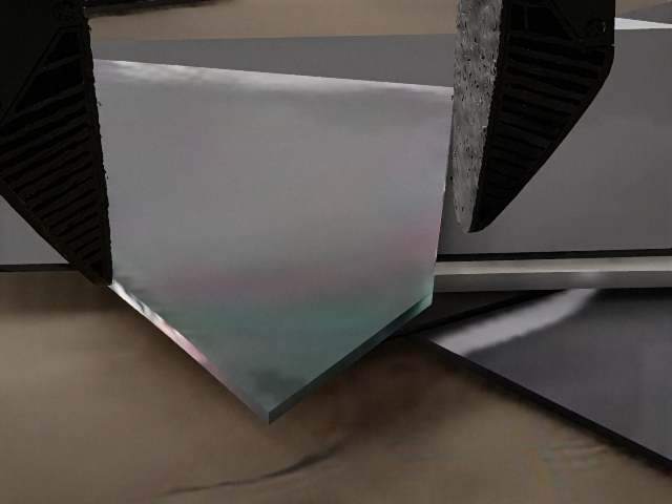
* **measured depth of the iridescent sheet located at (293, 168):** 0.574 m.
* **measured depth of point (311, 273):** 0.534 m.
* **measured depth of point (126, 257):** 0.540 m.
* **measured depth of point (479, 210):** 0.523 m.
* **measured depth of point (534, 128):** 0.511 m.
* **measured depth of point (391, 1):** 0.693 m.
* **range to point (512, 231):** 0.555 m.
* **point (311, 273) to the iridescent sheet located at (293, 168) straight line:** 0.048 m.
